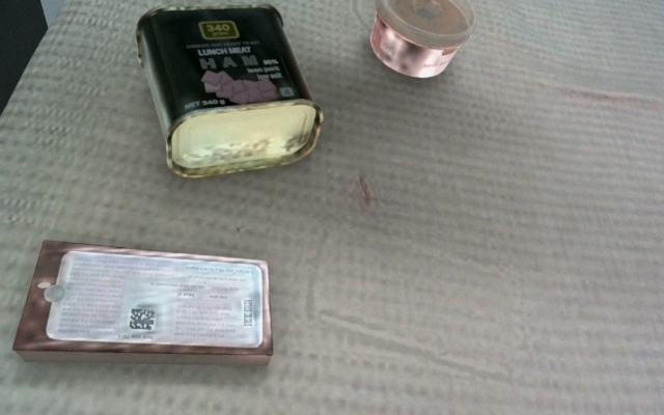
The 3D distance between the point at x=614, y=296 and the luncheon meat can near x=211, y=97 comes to 29.6 cm.
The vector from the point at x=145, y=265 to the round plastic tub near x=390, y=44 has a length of 25.5 cm.
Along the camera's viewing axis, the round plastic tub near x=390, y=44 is 40.0 cm out.
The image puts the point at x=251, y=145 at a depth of 31.9 cm.
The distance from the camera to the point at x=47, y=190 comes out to 29.5 cm.
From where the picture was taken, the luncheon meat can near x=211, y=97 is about 28.2 cm away.
